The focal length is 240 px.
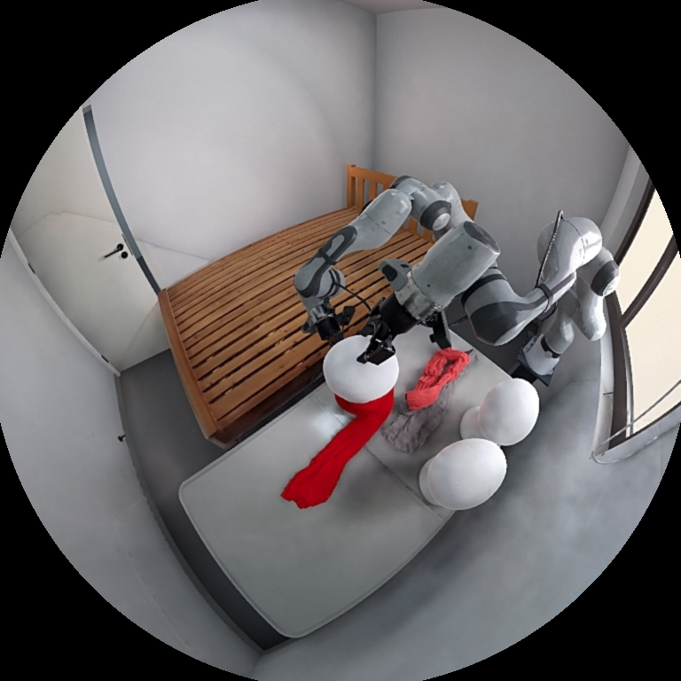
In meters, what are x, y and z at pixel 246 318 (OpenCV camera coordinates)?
(-0.533, -0.123, 1.288)

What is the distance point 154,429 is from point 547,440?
2285 millimetres

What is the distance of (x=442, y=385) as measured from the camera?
2.314ft

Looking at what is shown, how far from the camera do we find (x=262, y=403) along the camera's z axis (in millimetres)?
996

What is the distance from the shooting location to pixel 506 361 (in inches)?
65.45

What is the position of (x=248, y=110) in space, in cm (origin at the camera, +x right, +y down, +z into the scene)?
(-68.0, -170.4, 111.0)

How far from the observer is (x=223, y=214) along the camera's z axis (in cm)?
160.2

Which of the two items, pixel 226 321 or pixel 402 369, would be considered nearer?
pixel 402 369

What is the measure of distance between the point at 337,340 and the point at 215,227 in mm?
1629

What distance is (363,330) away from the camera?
0.548m

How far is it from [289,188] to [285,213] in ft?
0.806

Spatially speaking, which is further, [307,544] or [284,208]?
[284,208]

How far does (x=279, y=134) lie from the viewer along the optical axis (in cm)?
141.4

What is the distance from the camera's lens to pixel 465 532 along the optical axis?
0.667 metres

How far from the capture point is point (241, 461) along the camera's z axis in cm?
63.1

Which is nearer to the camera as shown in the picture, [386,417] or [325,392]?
[386,417]

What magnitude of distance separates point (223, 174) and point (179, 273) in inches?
34.38
